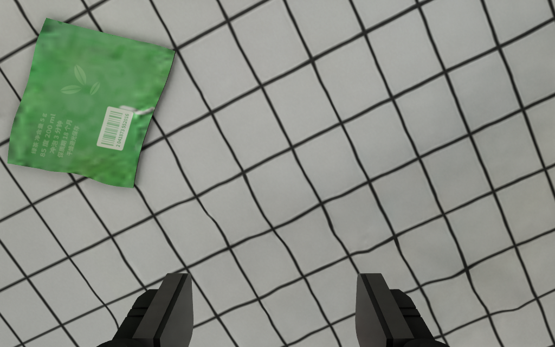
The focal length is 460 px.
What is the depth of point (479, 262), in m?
0.339
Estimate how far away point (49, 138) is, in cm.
31.1
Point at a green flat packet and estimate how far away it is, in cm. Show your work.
Position in the image: (98, 97)
Edge pixels: (71, 172), (109, 33)
Size in the image = √((109 - 71)² + (172 - 33)²) = 144 px
Physical size ≈ 9.9 cm
Depth = focal length · physical size / size in the image = 460 · 9.9 / 144 = 31.6 cm
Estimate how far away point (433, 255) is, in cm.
33.8
